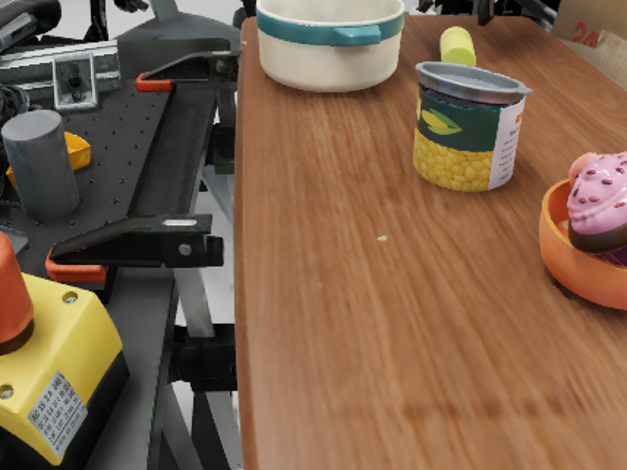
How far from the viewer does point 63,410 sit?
0.231 m

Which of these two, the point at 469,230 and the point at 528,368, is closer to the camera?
the point at 528,368

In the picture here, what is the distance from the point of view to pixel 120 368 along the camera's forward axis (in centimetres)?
28.3

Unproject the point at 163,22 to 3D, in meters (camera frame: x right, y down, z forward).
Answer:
(-0.397, -0.520, 1.414)

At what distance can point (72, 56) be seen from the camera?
0.506 meters

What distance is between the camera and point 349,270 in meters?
0.291

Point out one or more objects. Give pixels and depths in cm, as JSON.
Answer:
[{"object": "emergency stop button", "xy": [54, 362], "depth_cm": 23.1}, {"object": "grey cylinder", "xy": [54, 191], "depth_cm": 36.9}, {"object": "pink toy cupcake", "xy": [617, 195], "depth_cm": 21.8}, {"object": "cream round container", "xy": [346, 18], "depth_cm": 52.5}]

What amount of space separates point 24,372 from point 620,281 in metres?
0.256

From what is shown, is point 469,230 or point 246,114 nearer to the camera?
point 469,230

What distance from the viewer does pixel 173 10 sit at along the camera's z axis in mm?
1418

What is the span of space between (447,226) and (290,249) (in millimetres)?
86

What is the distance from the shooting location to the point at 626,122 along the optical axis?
1.371ft

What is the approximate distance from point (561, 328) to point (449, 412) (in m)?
0.072

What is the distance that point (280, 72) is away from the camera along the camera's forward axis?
455 mm

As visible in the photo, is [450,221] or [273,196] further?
[273,196]

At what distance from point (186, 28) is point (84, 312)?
125.4 cm

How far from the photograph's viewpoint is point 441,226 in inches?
12.53

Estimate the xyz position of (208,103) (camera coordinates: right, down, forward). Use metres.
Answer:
(-0.101, -0.121, 0.548)
